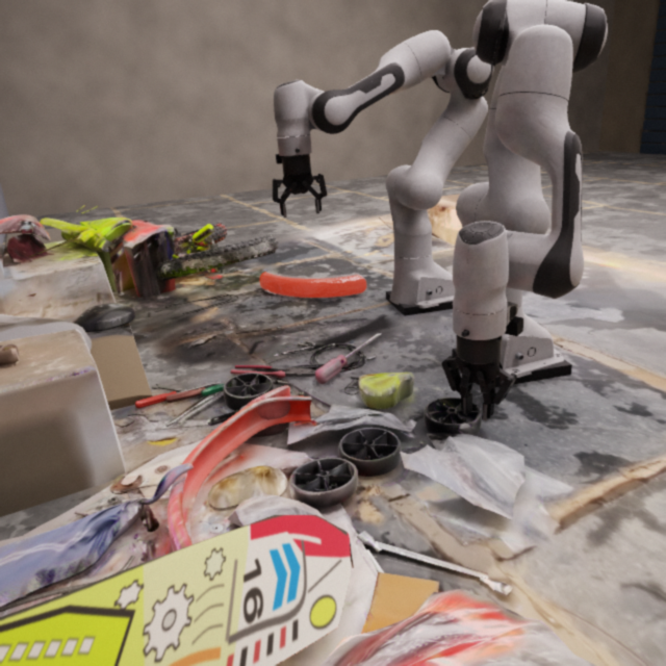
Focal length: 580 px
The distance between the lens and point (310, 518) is 74.8 cm.
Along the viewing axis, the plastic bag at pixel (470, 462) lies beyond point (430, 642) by 41.0 cm.
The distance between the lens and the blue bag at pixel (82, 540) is 81.8 cm.
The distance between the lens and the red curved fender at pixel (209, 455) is 99.5 cm.
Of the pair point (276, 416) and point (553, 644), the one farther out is point (276, 416).
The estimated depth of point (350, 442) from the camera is 103.8 cm.
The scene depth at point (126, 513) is 86.3 cm.
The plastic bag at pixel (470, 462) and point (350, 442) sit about 22.4 cm from each other.
